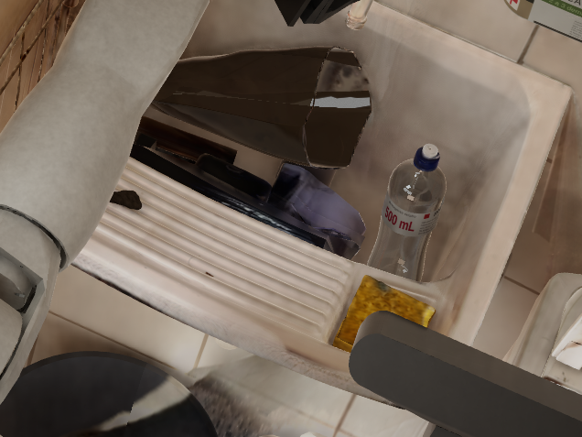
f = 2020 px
**Question:** The clear bottle near 404,222: less than 1.4m from camera? Yes or no?
**Answer:** No

**Question:** What is the distance between the camera and pixel 548,389, in metres? Leave out the unit.
**Answer:** 1.07

**Question:** is pixel 556,333 nearer to camera compared to pixel 61,238
Yes or no?
**Answer:** No

**Question:** Can you tell me which is farther away, pixel 500,420 or the dark brown container near 283,84?
**Answer:** dark brown container near 283,84

